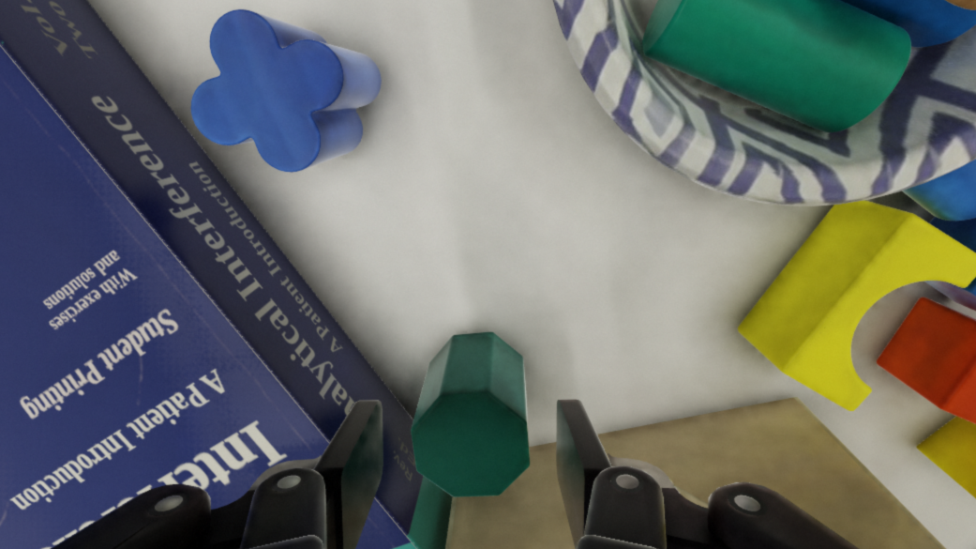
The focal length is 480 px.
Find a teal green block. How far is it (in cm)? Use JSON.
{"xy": [482, 406], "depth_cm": 14.9}
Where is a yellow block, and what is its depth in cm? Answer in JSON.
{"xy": [863, 259], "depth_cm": 14.6}
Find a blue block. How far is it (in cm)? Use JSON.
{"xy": [265, 99], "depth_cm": 12.7}
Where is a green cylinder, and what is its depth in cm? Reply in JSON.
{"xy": [796, 71], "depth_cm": 12.4}
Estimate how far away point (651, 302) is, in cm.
18.1
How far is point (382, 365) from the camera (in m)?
0.192
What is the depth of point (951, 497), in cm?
19.7
